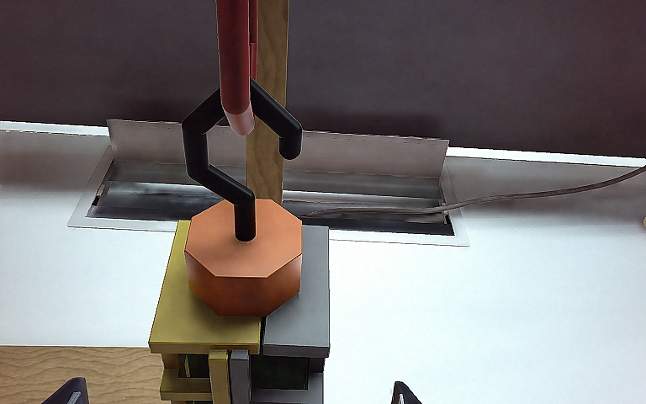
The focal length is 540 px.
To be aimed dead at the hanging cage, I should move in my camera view up.
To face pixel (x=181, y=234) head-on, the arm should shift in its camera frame up.
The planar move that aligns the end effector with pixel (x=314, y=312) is 16 mm right and 7 mm up.
